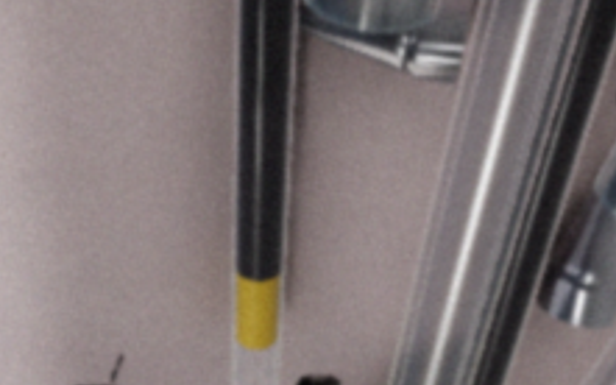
Operator: Find the distance between the surface at x=347, y=364 and the camera. Answer in centimetres.
Robot: 14.6 cm
Operator: Estimate the distance between the camera and the surface at x=176, y=191. Answer in centimetres.
Robot: 12.9 cm
Operator: Report the depth value at the surface at x=85, y=6. Answer in centimetres.
Robot: 11.6 cm
Operator: camera to the surface at x=213, y=126 distance pls
Answer in centimetres.
Robot: 12.5 cm
